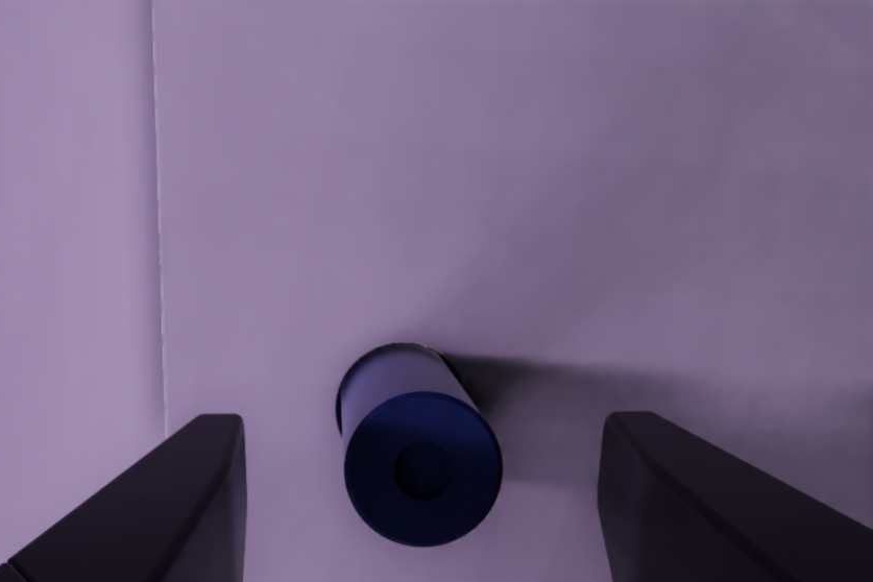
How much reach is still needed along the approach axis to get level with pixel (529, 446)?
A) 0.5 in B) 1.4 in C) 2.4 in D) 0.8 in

B) 1.4 in

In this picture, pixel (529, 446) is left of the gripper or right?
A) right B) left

A) right

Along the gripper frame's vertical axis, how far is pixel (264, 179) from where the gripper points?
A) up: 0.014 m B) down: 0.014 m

A) up: 0.014 m

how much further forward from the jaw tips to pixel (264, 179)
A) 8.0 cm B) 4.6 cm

B) 4.6 cm

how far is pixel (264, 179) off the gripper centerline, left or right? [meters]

Left: 0.017 m

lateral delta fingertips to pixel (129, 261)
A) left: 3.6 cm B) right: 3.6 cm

A) left: 3.6 cm

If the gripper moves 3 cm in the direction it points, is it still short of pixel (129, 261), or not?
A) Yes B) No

A) Yes

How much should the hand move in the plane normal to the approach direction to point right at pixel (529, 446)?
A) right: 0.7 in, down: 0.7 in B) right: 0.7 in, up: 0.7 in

A) right: 0.7 in, down: 0.7 in

